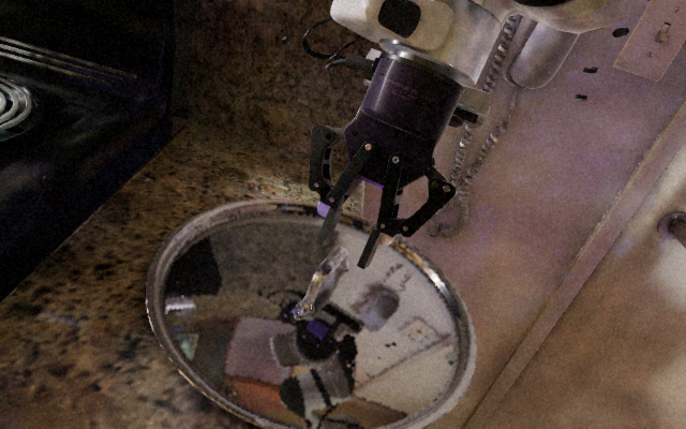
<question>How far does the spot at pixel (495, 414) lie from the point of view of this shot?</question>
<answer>approximately 41.1 inches</answer>
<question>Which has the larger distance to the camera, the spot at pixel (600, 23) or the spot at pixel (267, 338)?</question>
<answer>the spot at pixel (267, 338)</answer>
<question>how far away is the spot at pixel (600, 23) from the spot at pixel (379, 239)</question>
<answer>approximately 8.9 inches</answer>
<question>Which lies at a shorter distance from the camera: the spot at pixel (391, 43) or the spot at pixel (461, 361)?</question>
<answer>the spot at pixel (391, 43)</answer>
